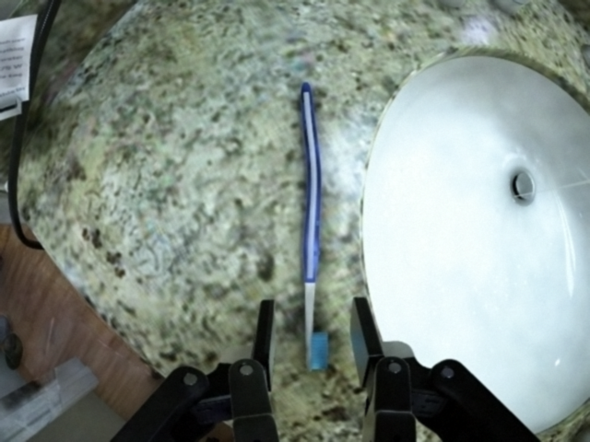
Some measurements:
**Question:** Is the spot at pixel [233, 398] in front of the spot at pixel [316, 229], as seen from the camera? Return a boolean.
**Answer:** true

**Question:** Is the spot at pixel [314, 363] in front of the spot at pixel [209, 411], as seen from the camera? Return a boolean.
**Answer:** false

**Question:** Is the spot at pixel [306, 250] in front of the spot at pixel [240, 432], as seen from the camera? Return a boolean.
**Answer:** false

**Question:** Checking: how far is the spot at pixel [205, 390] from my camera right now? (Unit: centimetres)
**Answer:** 8.5 cm.

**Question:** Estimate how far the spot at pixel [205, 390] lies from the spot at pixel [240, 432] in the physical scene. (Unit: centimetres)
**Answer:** Around 2.3 cm, point to point.

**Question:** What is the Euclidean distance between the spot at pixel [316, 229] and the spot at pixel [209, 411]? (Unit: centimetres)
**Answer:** The distance is about 11.4 cm.

